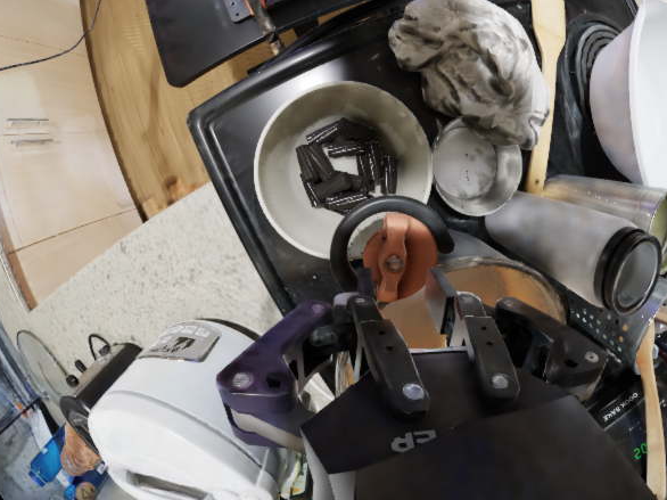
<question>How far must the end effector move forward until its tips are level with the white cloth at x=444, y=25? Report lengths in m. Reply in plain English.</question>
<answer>0.114 m forward.</answer>
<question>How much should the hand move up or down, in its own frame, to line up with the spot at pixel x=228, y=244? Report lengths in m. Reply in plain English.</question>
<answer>The TCP, moving up or down in the gripper frame to center on the spot at pixel x=228, y=244, needs to go 0.057 m down.</answer>
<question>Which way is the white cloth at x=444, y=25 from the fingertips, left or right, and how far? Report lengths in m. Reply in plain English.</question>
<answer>It's 0.062 m right.</answer>
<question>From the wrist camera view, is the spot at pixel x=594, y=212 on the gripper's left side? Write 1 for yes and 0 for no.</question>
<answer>0</answer>
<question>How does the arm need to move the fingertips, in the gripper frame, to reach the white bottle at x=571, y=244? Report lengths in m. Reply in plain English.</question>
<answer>That's 0.142 m right, 0.013 m up and 0.020 m forward.</answer>
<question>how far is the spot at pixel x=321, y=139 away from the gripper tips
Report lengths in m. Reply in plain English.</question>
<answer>My estimate: 0.183 m.</answer>
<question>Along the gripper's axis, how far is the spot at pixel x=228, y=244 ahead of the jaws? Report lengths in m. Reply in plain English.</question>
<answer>Around 0.235 m to go.</answer>
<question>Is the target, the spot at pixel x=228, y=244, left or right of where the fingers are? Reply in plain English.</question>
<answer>Left, judging by the image.</answer>
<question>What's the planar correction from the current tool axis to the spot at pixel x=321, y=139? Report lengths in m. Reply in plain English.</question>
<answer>To center the spot at pixel x=321, y=139 on the tool axis, the gripper moves 0.054 m left and 0.082 m up.</answer>
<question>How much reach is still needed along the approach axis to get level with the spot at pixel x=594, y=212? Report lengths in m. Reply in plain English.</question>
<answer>I'd say 0.027 m.</answer>
